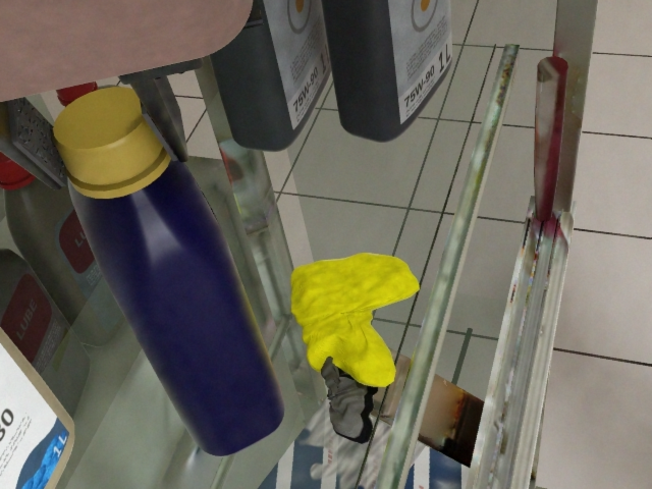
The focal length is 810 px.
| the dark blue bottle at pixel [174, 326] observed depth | 0.374 m |
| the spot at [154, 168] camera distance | 0.338 m |
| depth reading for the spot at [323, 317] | 0.506 m |
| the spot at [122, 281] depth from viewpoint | 0.357 m |
